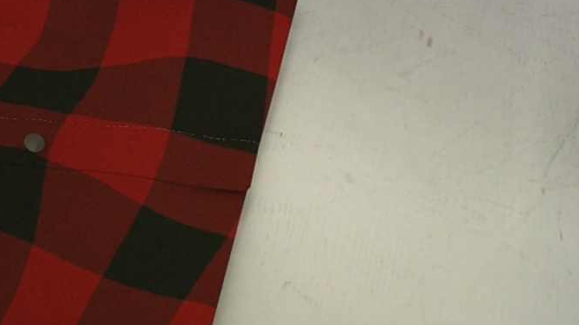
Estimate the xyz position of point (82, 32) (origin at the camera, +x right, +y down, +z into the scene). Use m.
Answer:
(-0.105, -0.066, 0.457)

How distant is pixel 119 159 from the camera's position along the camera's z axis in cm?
41.2

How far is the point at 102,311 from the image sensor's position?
369 millimetres

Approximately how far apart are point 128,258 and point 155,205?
0.099 feet

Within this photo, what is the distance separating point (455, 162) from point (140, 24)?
184mm

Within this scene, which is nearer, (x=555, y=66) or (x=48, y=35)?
(x=48, y=35)

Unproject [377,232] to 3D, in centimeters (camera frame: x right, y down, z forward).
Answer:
(4.5, 3.6, 44.4)

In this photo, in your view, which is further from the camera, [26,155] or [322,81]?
[322,81]

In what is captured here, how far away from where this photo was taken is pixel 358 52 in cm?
52.1

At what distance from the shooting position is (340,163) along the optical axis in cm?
46.7

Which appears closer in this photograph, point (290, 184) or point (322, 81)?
point (290, 184)

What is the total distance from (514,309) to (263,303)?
12.6 cm

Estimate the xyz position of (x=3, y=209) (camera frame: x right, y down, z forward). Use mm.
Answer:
(-125, 21, 393)

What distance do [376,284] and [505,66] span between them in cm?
18.6

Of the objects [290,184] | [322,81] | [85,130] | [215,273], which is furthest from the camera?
[322,81]

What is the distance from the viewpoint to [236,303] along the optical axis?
1.335 ft

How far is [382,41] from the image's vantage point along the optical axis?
53.0cm

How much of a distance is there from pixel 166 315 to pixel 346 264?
0.099 metres

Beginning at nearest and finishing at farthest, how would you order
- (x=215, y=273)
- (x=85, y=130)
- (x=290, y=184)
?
(x=215, y=273) < (x=85, y=130) < (x=290, y=184)

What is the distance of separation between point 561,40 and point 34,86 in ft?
1.070

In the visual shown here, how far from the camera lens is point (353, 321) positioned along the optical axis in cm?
41.0

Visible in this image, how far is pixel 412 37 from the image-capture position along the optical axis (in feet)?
1.760

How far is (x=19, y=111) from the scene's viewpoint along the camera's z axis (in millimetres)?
426
